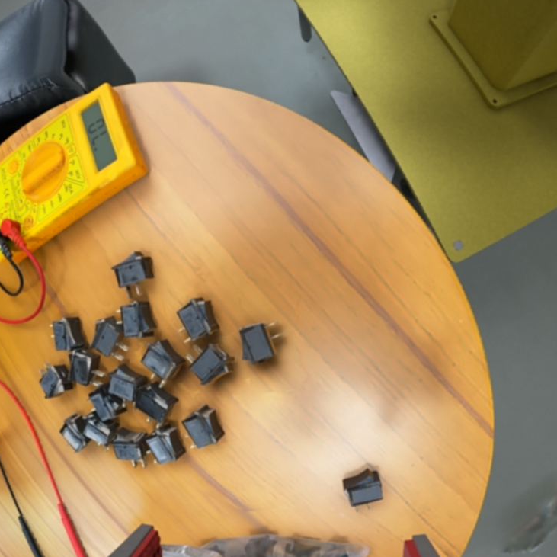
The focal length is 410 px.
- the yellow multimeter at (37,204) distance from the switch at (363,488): 258 millimetres
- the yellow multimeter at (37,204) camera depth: 226 millimetres
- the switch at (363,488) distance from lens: 198 millimetres
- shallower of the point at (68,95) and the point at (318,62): The point at (68,95)
